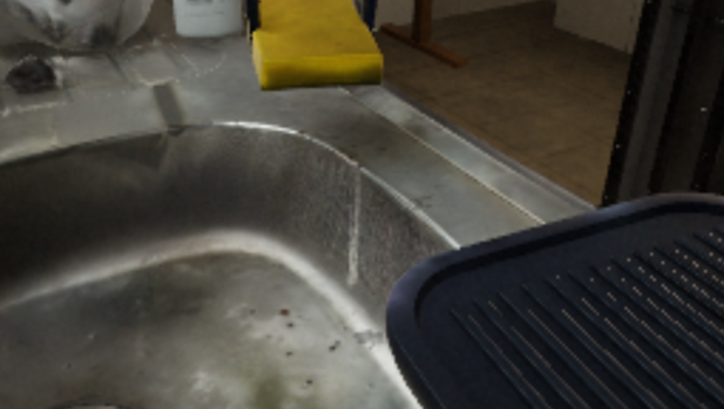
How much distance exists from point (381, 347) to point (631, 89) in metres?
0.62

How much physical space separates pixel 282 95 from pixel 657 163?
0.57 metres

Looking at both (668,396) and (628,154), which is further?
(628,154)

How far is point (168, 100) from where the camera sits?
0.55 meters

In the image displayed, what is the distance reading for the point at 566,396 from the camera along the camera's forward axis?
250mm

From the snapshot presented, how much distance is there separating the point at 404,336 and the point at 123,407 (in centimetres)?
23.3

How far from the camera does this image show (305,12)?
0.43 m

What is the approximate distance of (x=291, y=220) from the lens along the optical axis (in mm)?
539

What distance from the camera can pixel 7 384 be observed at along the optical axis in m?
0.43

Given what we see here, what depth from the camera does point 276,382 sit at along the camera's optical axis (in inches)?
17.20

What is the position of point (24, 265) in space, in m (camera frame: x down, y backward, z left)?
(0.045, -0.492, 0.251)

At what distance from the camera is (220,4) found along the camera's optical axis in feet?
2.21

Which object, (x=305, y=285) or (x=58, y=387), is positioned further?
(x=305, y=285)

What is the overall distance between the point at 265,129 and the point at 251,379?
18.6cm

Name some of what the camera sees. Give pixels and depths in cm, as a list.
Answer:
- yellow sponge (288,38): 39.4 cm

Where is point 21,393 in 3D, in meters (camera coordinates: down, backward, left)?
(0.118, -0.422, 0.216)

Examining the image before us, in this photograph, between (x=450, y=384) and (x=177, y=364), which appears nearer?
(x=450, y=384)

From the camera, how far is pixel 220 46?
68.1cm
